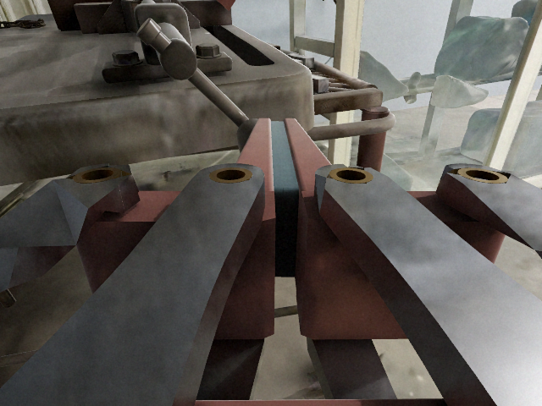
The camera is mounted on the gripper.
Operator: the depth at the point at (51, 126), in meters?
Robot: Approximately 0.17m.
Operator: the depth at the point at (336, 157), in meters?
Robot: Approximately 0.81m.
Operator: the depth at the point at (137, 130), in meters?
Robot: Approximately 0.19m.
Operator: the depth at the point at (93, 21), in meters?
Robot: Approximately 0.34m.
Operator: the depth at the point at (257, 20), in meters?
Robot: Approximately 1.58m.
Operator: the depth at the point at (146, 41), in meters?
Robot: Approximately 0.13m.
